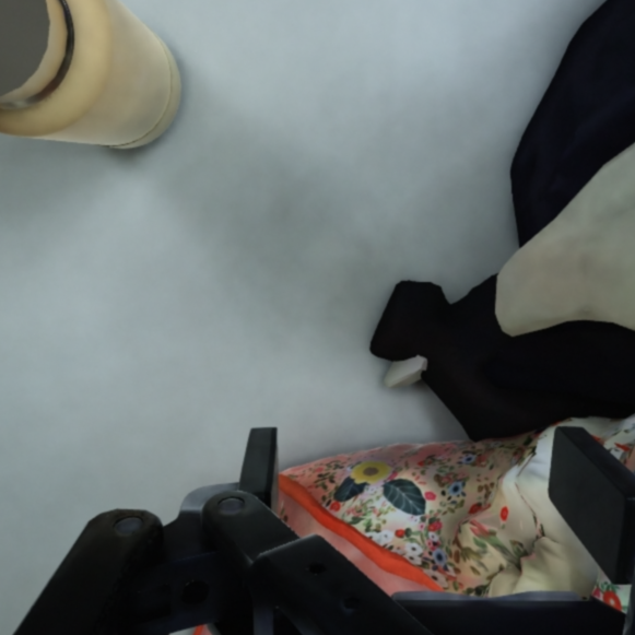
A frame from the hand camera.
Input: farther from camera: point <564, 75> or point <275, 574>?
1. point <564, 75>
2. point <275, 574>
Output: 1
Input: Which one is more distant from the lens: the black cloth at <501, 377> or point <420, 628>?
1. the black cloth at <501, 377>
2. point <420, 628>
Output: 1
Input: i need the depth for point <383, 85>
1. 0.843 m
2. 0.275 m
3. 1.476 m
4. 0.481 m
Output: 4
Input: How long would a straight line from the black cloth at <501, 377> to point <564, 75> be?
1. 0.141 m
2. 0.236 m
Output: 2
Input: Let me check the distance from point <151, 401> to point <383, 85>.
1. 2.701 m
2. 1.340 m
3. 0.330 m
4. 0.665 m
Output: 3
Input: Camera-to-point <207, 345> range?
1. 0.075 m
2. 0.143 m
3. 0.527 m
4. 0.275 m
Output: 3
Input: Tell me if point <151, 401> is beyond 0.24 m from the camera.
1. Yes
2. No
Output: 1
